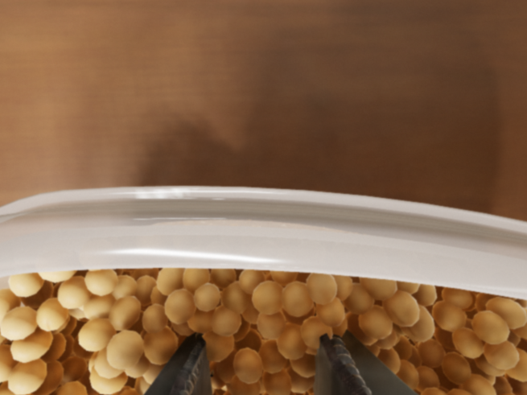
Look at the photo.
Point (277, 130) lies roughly 2.8 inches from the fingertips.
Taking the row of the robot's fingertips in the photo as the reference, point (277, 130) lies above it.
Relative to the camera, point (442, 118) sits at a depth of 4.6 inches.
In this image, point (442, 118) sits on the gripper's right.
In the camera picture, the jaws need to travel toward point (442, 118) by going up.
